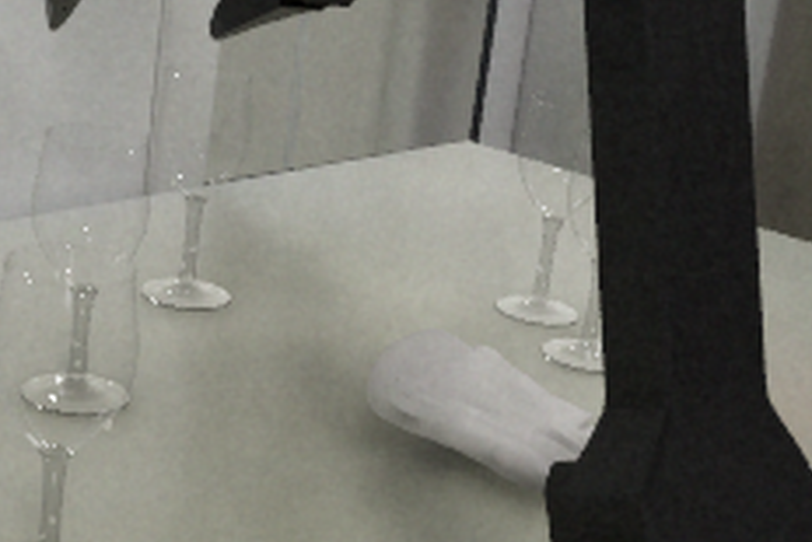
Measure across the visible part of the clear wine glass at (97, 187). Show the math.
Actual size ≈ 5.5 cm
Edges: (35, 178), (149, 196)
Apparent size = sqrt((149 - 35)^2 + (196 - 178)^2) = 115 px
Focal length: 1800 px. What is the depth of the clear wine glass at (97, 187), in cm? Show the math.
Depth = focal length * actual size / apparent size = 1800 * 5.5 / 115 = 86.1 cm
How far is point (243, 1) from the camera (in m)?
0.95
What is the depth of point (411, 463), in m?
0.92
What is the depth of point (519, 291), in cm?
121.9
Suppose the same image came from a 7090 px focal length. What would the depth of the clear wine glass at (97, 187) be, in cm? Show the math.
Depth = focal length * actual size / apparent size = 7090 * 5.5 / 115 = 339.1 cm
